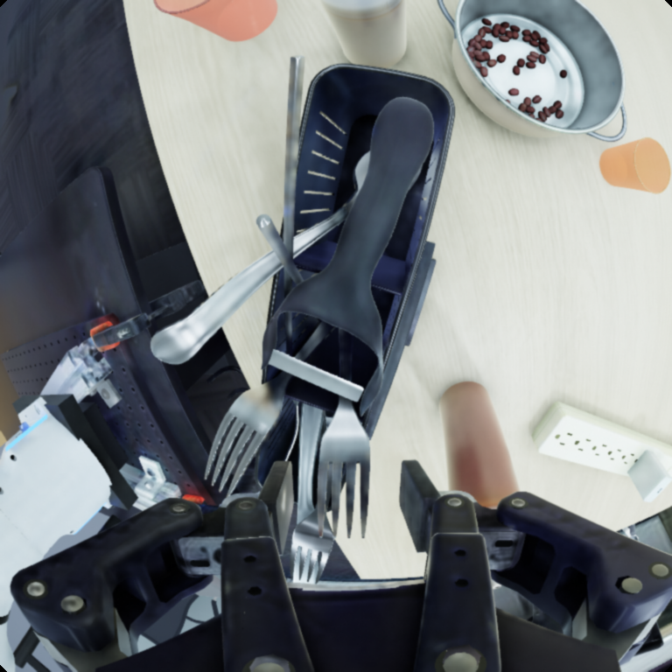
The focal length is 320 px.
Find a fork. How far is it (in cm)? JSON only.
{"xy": [346, 426], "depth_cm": 16.0}
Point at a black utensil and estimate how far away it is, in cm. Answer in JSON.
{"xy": [372, 214], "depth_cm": 11.2}
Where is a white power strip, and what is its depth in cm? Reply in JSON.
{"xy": [576, 440], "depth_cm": 24.3}
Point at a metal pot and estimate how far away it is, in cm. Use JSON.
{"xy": [591, 77], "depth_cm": 13.0}
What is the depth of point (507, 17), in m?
0.135
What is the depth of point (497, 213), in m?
0.209
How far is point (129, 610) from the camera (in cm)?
4.7
